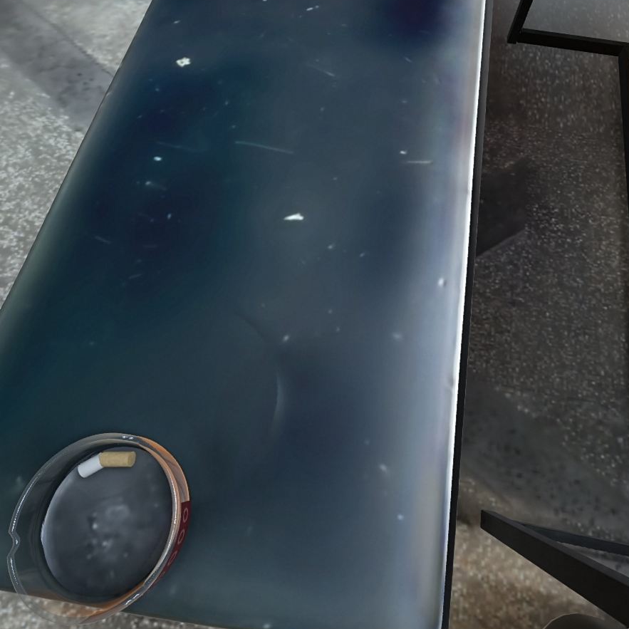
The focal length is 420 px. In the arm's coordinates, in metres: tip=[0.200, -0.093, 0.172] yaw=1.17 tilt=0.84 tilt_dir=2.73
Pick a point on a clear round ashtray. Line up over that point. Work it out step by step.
Clear round ashtray: at (94, 555)
Where the gripper would land: (353, 482)
Offset right in the image: about -0.175 m
Offset up in the image: about -0.045 m
Image right, in the arm's axes = (cos(yaw), sin(yaw)) = (cos(1.17), sin(1.17)) = (0.390, 0.921)
Image up, in the arm's axes = (-sin(yaw), cos(yaw)) = (-0.921, 0.390)
Move = offset right * image right + offset up * image up = -0.175 * (0.390, 0.921) + (-0.045) * (-0.921, 0.390) = (-0.027, -0.179) m
New position = tip + move = (0.200, -0.093) + (-0.027, -0.179) = (0.173, -0.272) m
Distance to move = sqrt((-0.027)^2 + (-0.179)^2) = 0.181 m
Already lined up (within 0.02 m)? 0.181 >= 0.02, so no
